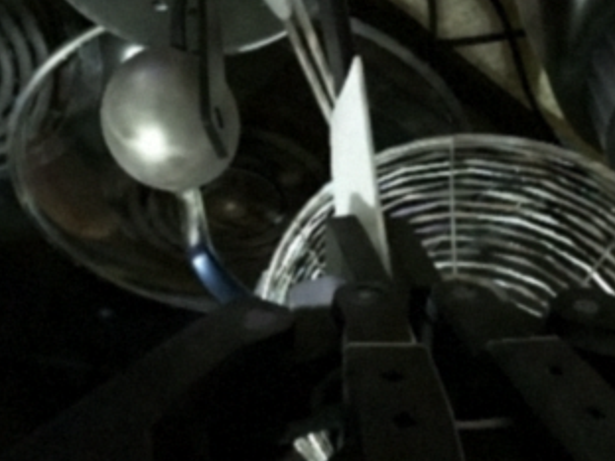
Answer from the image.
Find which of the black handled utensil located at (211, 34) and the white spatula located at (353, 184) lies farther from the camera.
the black handled utensil
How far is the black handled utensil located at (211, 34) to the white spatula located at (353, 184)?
103 millimetres
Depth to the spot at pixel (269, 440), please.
120 millimetres
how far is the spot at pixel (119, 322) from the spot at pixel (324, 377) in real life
561 millimetres
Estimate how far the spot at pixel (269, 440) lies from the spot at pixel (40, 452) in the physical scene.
44 millimetres
